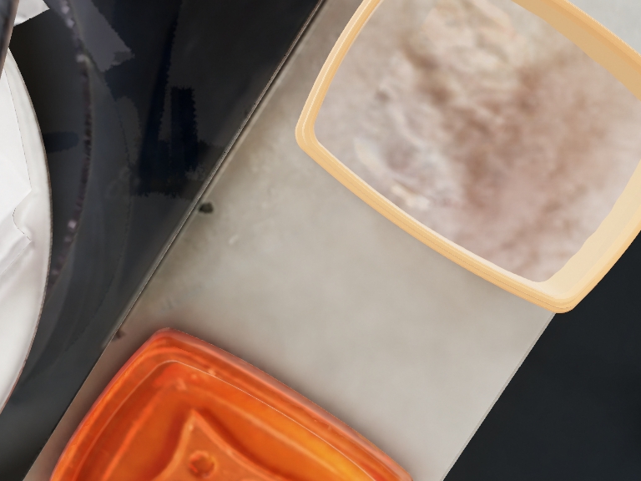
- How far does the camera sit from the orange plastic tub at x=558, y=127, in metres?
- 0.315 metres
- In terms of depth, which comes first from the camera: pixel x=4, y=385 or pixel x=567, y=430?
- pixel x=4, y=385
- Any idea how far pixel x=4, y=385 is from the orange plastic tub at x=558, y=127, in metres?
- 0.183 metres
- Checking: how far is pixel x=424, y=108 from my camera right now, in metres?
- 0.311 metres
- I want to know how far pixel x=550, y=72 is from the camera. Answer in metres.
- 0.313 metres
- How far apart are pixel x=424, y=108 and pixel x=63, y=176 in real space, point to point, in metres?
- 0.117 metres
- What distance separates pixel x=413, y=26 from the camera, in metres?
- 0.311 metres
